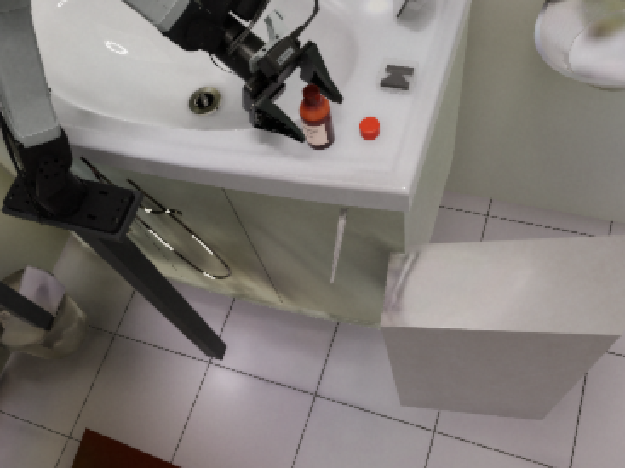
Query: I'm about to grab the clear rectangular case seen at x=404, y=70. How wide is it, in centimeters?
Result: 5.3
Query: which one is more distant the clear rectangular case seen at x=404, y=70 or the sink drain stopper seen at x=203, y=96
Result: sink drain stopper
